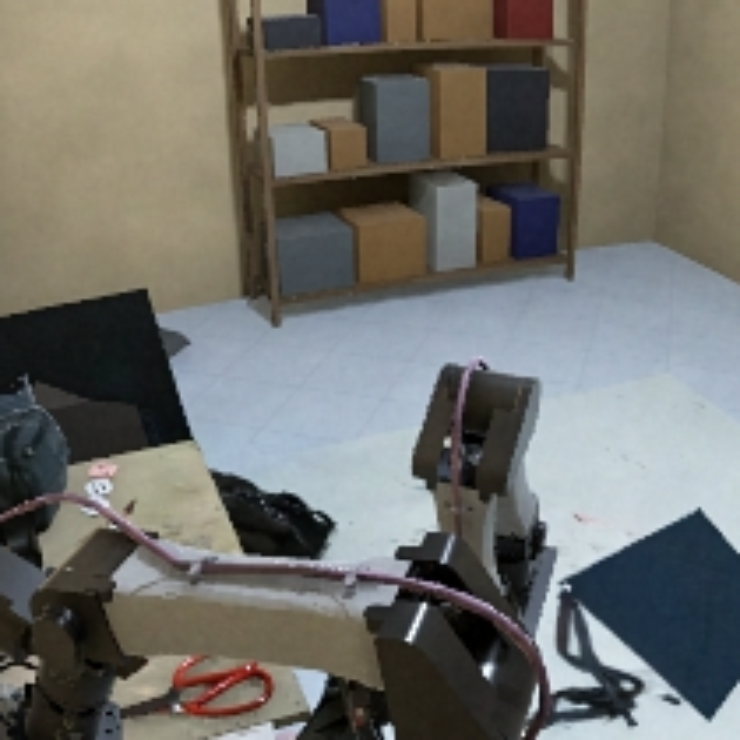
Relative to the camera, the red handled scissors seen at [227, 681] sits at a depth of 95 centimetres.
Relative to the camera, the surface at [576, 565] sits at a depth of 215 centimetres.
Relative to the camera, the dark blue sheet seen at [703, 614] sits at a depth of 196 centimetres.
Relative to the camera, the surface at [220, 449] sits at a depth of 269 centimetres.
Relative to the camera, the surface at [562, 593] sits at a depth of 205 centimetres.
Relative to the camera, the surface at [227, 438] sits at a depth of 275 centimetres.
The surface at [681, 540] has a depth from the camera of 223 centimetres.
